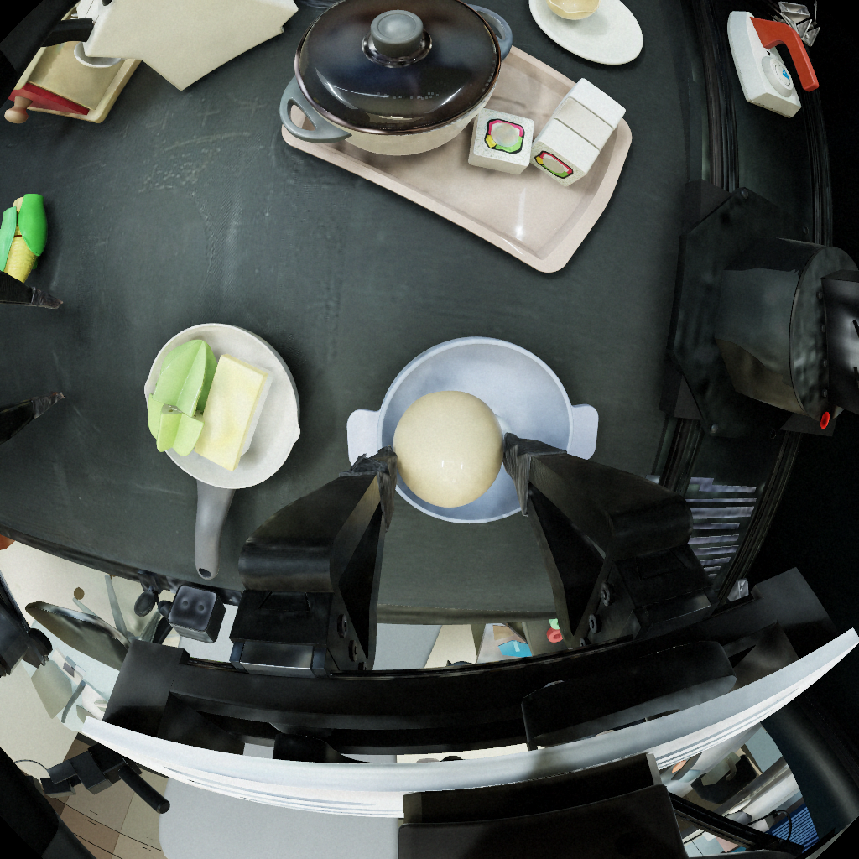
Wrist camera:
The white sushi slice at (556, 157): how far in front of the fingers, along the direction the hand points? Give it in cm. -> 13.6 centimeters
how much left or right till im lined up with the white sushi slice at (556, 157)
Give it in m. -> 0.078 meters right
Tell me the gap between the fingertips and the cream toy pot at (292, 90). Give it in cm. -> 22.2 centimeters
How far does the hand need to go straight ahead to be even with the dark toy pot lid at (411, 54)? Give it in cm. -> 10.5 centimeters
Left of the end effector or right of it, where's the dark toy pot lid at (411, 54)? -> left
